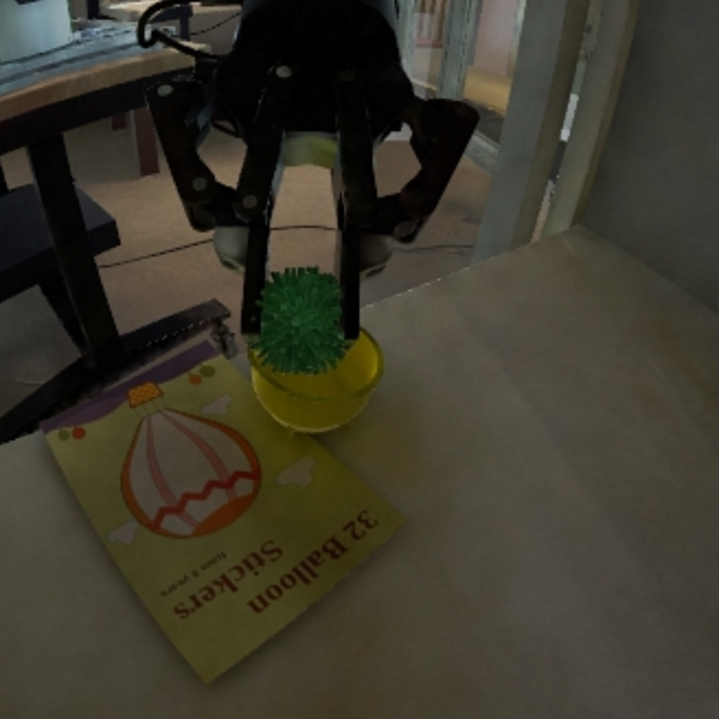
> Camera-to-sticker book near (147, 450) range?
207 mm.
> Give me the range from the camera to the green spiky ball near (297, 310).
155 mm.
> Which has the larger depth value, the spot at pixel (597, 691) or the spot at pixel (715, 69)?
The spot at pixel (715, 69).
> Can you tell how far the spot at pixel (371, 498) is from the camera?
202 mm.
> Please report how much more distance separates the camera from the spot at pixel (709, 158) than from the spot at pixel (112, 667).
142 mm.
